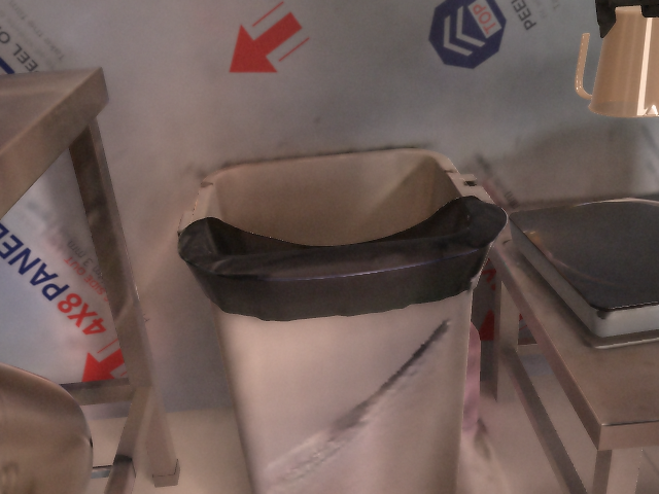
Question: Going by depth from the camera, is the spot at (x=494, y=380) the nearer one relative to the spot at (x=75, y=414)? Return a boolean.
Answer: False

Question: Going by depth from the camera, is the spot at (x=355, y=238) the nearer one relative to the spot at (x=609, y=221)? Return a boolean.
Answer: False

Question: Going by depth from the camera, is the spot at (x=465, y=406) the nearer one relative to the spot at (x=269, y=435)? Return a boolean.
Answer: False

Question: Based on this photo, what's the distance between the spot at (x=393, y=222) and the spot at (x=465, y=406)? (in metres) Just the number.
Answer: 0.39

Question: distance camera the spot at (x=393, y=222)
(in metres) Just the number.
Answer: 1.25

